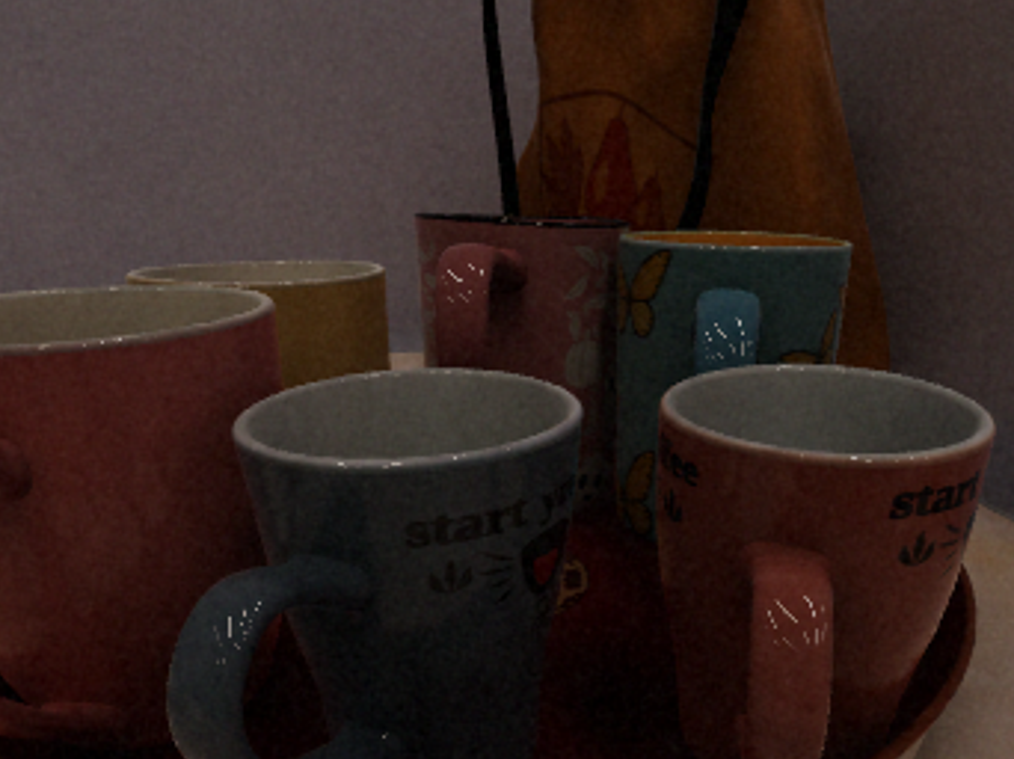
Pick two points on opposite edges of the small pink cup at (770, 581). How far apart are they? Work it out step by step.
Actual span ≈ 5.9 cm
Edges: (661, 577), (954, 588)
Span in the image = √((954 − 661)² + (588 − 577)²) = 293 px
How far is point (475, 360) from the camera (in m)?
0.246
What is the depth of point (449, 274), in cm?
24.3
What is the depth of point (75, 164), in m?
0.574
